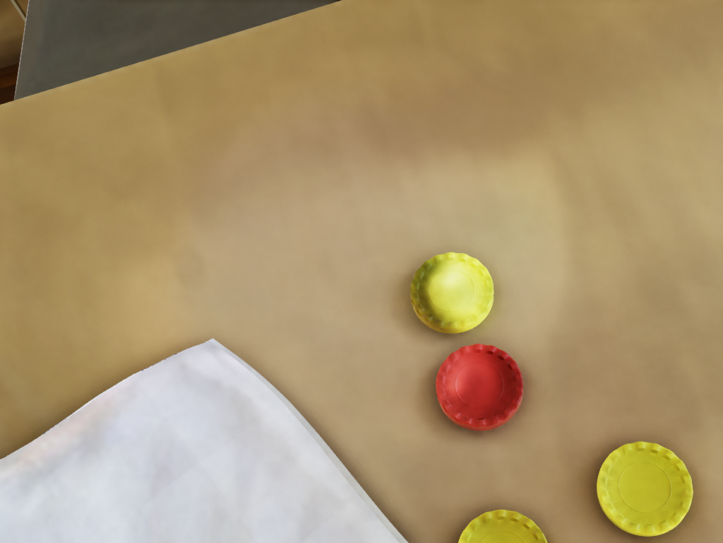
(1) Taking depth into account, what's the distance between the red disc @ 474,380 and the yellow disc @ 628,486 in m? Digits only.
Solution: 0.064
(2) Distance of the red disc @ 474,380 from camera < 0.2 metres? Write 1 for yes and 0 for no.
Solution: 0
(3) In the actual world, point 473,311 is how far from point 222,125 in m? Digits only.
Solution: 0.138
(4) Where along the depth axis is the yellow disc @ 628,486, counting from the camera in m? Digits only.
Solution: 0.360
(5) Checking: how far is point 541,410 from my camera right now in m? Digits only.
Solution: 0.381
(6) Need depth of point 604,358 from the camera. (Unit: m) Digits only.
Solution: 0.386
